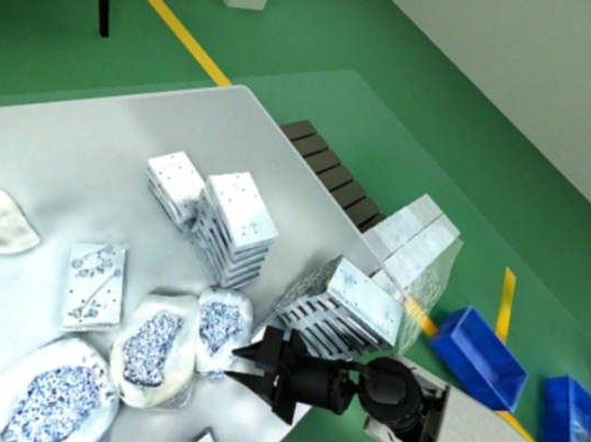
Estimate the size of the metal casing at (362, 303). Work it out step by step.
Actual span: about 13.7 cm
Edge pixels: (330, 277), (396, 332)
Span in pixels = sqrt((396 - 330)^2 + (332 - 277)^2) = 86 px
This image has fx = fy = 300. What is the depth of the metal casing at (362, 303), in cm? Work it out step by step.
Depth = focal length * actual span / span in pixels = 300 * 13.7 / 86 = 47.8 cm
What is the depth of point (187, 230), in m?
0.607
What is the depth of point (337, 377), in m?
0.348
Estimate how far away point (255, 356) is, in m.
0.448
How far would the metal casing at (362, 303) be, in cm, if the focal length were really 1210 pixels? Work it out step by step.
Depth = focal length * actual span / span in pixels = 1210 * 13.7 / 86 = 192.8 cm
